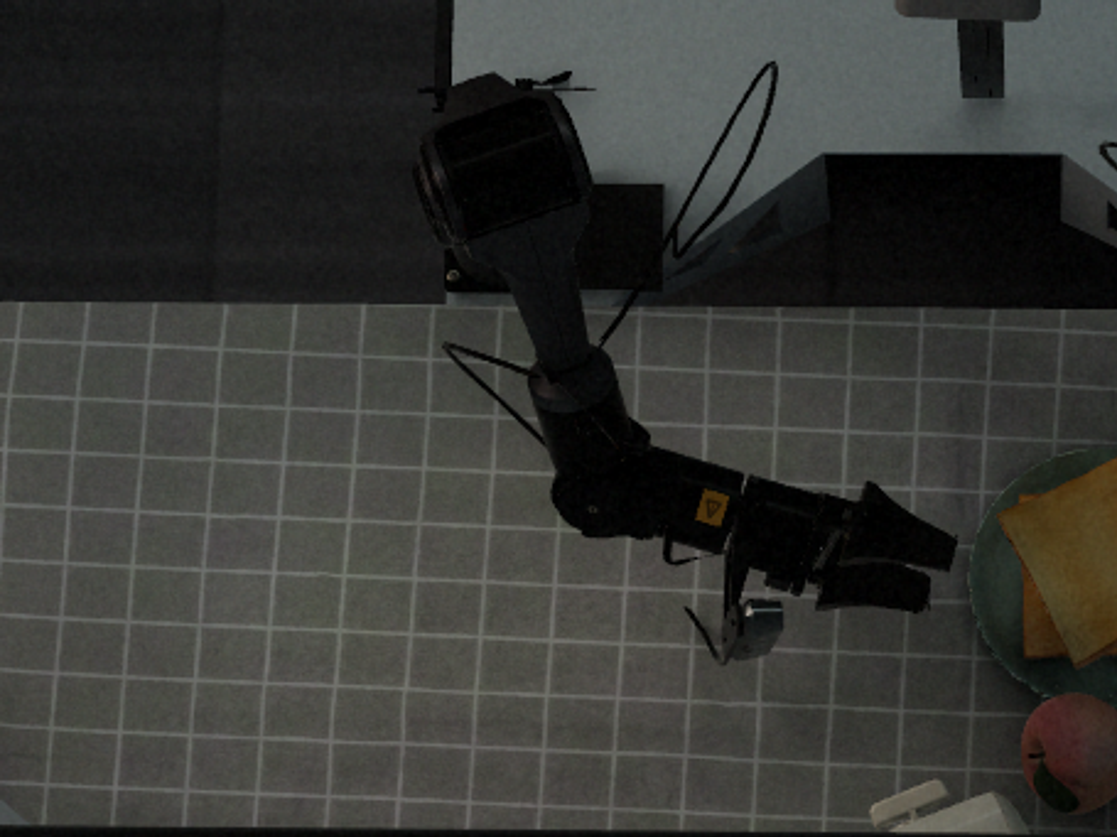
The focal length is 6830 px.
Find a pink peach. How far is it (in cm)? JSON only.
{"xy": [1088, 742], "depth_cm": 454.4}
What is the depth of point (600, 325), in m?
4.700
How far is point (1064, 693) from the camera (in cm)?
462.7
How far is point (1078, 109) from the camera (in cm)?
474.1
